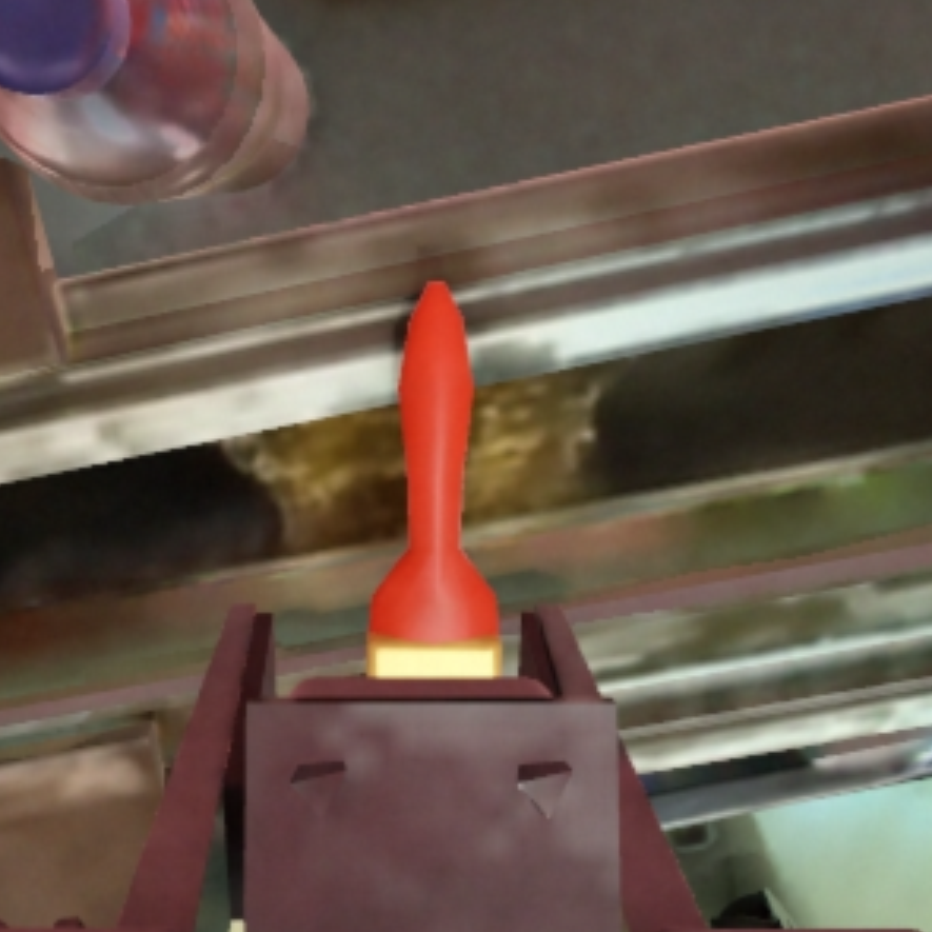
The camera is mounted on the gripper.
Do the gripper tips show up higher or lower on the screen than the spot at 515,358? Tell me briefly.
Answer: In the photo, the gripper tips appear lower than the spot at 515,358.
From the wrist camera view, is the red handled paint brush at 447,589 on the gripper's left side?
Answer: no
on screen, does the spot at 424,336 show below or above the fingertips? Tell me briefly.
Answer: The spot at 424,336 appears above the fingertips in the image.
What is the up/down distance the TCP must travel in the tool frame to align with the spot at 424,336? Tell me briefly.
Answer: 2.4 cm up in the wrist view.
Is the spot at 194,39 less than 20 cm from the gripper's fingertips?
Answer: yes
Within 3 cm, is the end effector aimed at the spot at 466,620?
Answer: no
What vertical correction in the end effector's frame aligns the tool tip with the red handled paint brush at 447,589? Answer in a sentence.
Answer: You'd move 4.2 cm down.
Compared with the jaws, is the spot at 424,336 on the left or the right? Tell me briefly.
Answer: Should be right.
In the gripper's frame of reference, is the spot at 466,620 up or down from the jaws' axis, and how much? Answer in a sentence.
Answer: Move 5.1 cm down.
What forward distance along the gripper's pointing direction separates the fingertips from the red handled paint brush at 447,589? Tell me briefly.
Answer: Still 9.7 cm.
